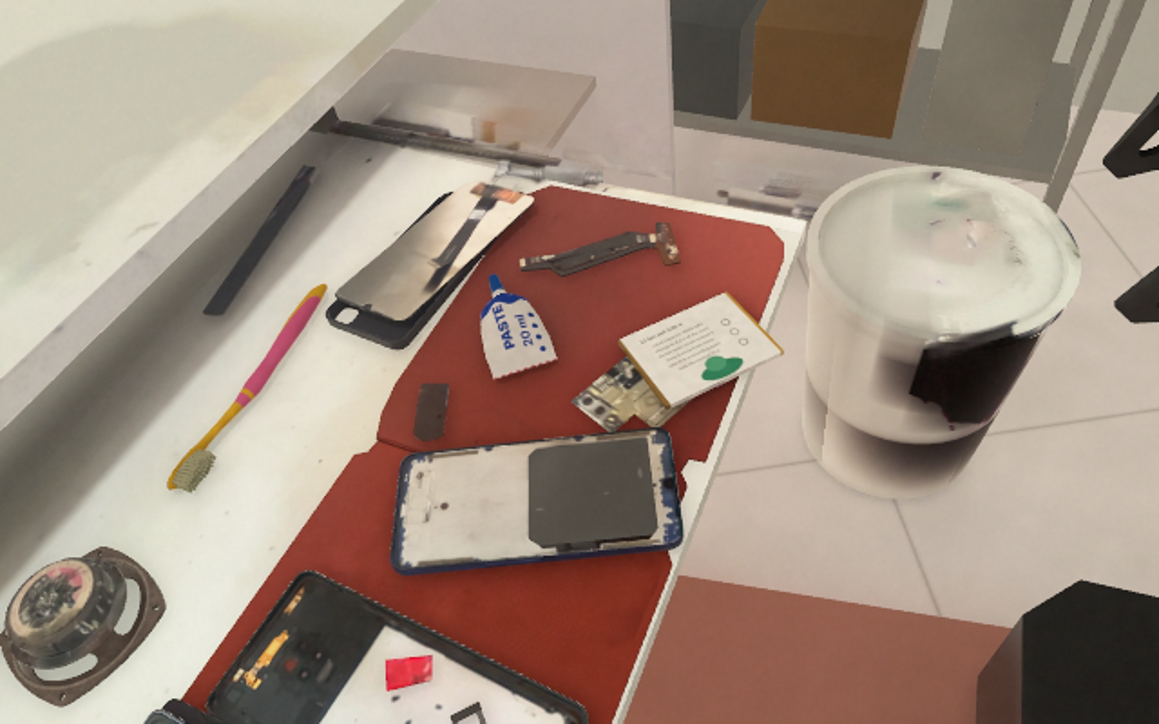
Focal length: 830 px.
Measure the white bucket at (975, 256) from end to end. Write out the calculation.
Real size ≈ 50.0 cm
Endpoints: (815, 459), (993, 177)
Size in the image = √((993 - 815)² + (459 - 177)²) = 333 px
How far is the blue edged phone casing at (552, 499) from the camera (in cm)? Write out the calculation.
Real size ≈ 16.1 cm
Endpoints: (395, 515), (677, 487)
Size in the image = √((677 - 395)² + (515 - 487)²) = 283 px
Depth = focal length × real size / size in the image = 830 × 16.1 / 283 = 47.2 cm
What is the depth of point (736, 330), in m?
0.535
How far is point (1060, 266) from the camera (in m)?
1.064
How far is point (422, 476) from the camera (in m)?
0.488
